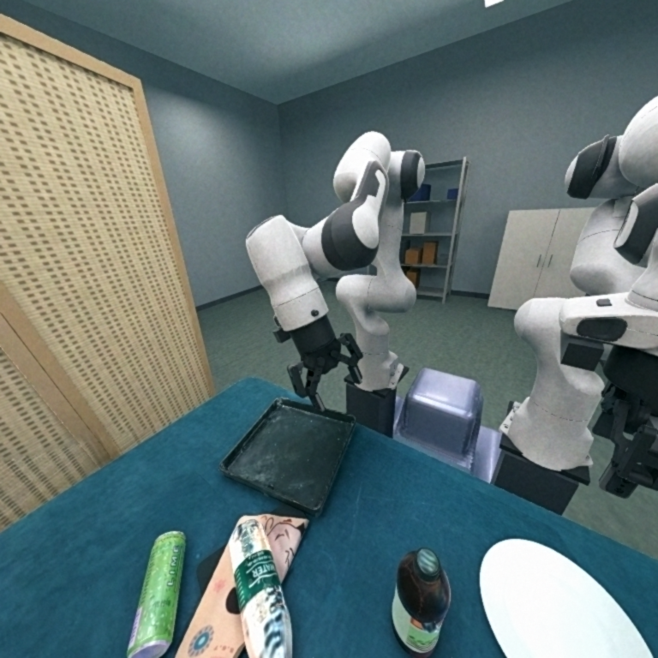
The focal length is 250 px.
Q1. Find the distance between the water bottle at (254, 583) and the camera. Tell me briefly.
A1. 0.391 meters.

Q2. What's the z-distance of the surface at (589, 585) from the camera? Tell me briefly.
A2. 0.410 meters.

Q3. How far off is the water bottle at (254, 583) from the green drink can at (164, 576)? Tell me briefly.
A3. Looks like 0.157 meters.

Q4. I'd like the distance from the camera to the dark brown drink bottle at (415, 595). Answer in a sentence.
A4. The camera is 0.308 meters from the dark brown drink bottle at (415, 595).

